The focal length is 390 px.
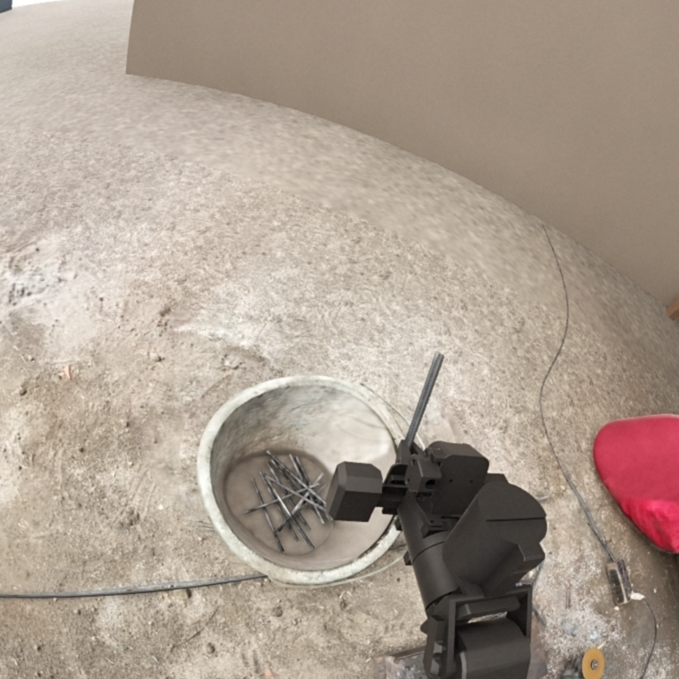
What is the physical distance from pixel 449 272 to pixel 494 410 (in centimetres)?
53.0

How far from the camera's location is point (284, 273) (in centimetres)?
106.6

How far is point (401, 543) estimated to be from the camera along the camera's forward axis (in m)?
0.696

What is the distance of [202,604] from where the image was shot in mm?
537

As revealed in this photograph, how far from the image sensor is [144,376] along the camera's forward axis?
2.545ft

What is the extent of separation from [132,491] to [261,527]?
0.840ft

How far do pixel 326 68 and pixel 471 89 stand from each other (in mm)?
713

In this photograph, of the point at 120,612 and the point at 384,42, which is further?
the point at 384,42

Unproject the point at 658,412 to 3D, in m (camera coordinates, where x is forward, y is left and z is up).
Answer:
(1.229, -1.328, -0.275)

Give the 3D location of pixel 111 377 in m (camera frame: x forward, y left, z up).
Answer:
(0.751, 0.498, -0.068)

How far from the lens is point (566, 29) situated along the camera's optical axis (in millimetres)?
1172

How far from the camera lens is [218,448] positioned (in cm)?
54.6

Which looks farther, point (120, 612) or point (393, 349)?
point (393, 349)

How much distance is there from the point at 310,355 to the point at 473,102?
5.090ft

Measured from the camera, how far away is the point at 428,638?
0.680 ft

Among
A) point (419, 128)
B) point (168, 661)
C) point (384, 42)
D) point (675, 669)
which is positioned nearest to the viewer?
point (168, 661)

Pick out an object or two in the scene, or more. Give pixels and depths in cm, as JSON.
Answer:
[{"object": "dirty power strip", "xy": [623, 592], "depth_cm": 66.4}]

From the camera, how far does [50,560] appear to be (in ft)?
1.608
